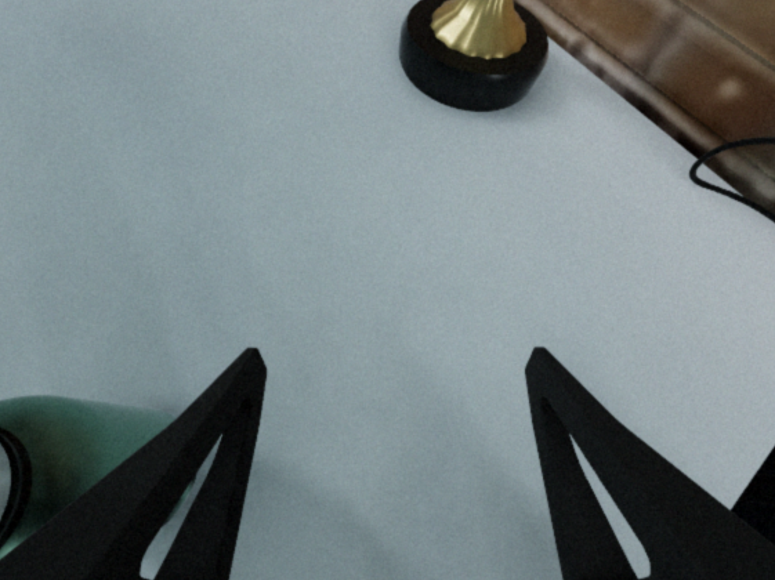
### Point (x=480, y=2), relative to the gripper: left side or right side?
right

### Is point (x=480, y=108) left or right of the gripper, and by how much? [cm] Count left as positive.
-7.4

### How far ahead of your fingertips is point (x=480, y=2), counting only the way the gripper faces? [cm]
30.1

